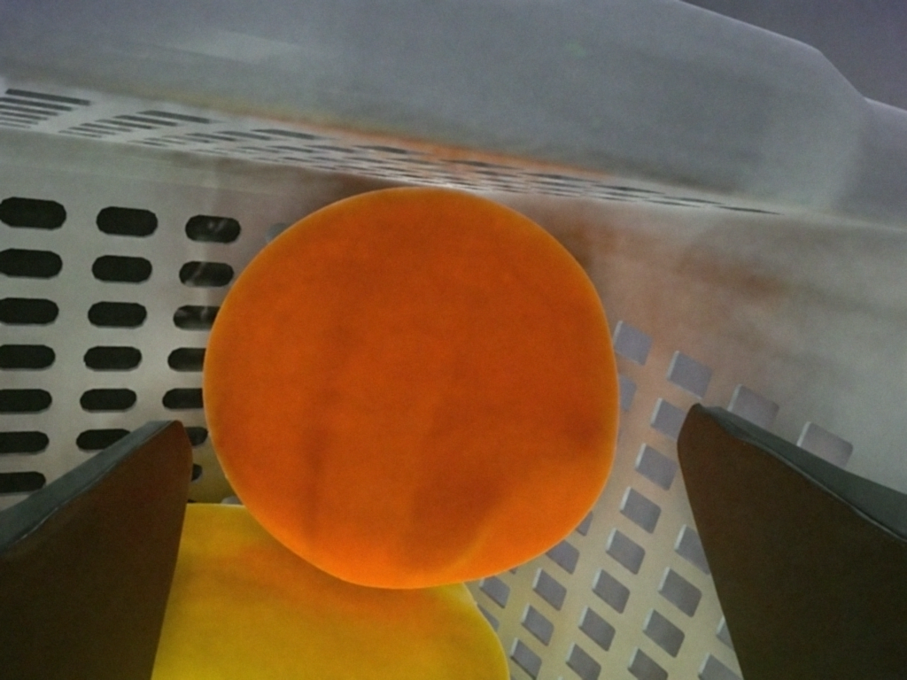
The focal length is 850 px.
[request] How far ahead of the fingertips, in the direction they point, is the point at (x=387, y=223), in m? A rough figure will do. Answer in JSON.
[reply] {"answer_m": 0.02}
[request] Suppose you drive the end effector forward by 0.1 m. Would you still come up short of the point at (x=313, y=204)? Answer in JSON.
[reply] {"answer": false}
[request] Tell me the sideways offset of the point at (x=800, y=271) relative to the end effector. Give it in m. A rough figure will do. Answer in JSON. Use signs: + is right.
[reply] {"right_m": 0.06}
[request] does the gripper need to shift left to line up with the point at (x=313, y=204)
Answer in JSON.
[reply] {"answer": true}
